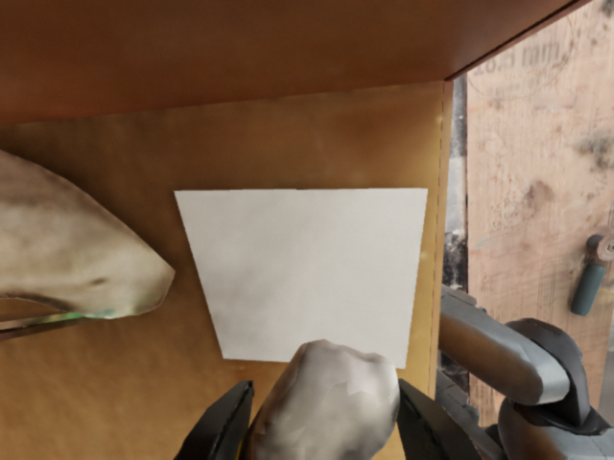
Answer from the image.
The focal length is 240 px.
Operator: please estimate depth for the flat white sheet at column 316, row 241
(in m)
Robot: It's 0.147 m away.
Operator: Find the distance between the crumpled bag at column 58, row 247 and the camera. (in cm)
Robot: It's 10.0 cm away.
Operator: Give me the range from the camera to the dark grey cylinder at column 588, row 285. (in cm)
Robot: Estimated at 98.2 cm.
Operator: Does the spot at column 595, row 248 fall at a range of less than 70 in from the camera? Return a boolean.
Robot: true
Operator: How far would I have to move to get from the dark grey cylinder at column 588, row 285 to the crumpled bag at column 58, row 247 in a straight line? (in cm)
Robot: I'd say 153.4 cm.
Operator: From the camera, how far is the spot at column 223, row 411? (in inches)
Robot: About 2.6 in.
